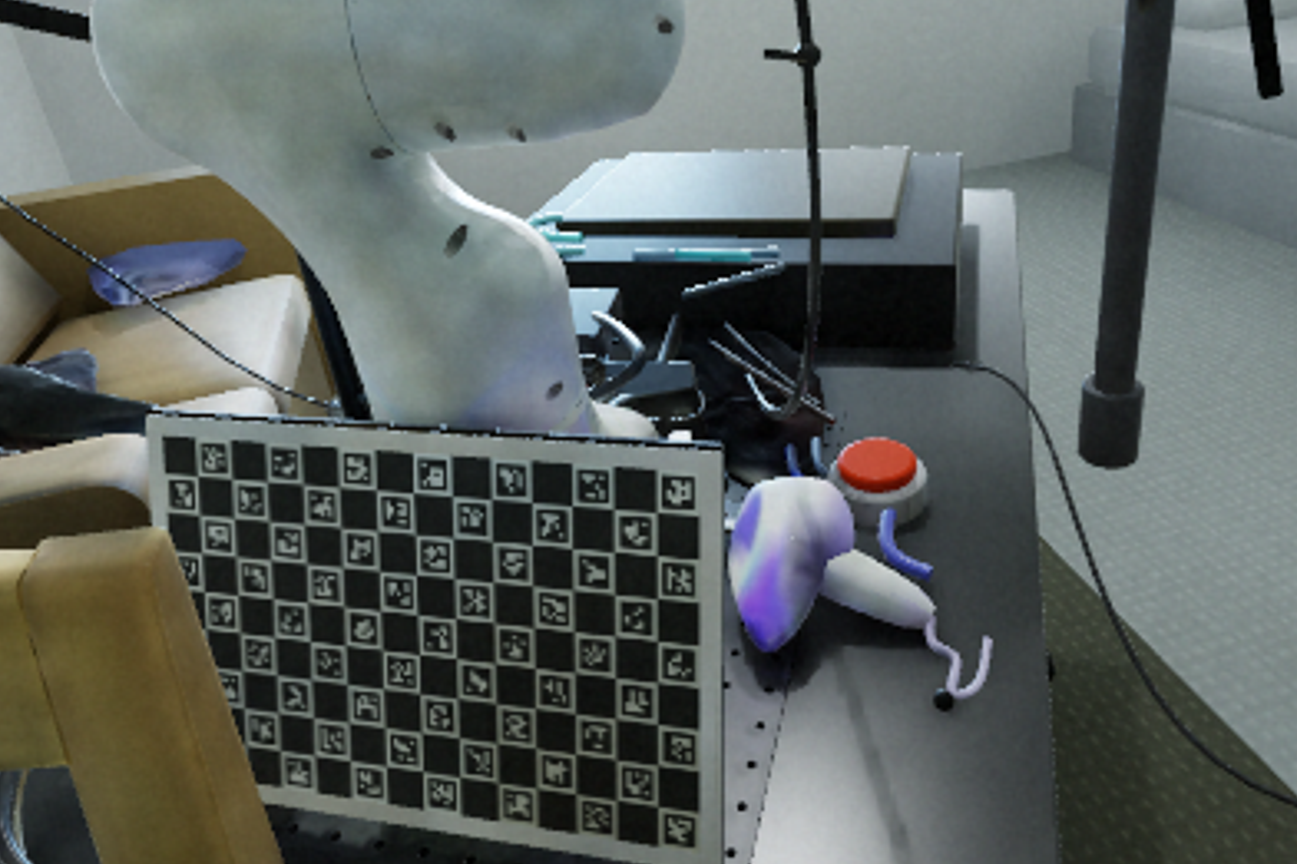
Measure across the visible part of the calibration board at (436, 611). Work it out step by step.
Actual size ≈ 20.2 cm
Opposite edges: (423, 827), (448, 427)
Size in the image = √((448 - 423)² + (827 - 427)²) = 401 px
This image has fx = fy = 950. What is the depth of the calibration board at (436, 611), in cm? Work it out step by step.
Depth = focal length × actual size / size in the image = 950 × 20.2 / 401 = 47.9 cm
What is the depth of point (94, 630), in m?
0.260
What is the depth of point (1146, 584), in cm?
164.6
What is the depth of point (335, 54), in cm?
37.9
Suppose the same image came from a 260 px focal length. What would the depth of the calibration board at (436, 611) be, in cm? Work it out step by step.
Depth = focal length × actual size / size in the image = 260 × 20.2 / 401 = 13.1 cm
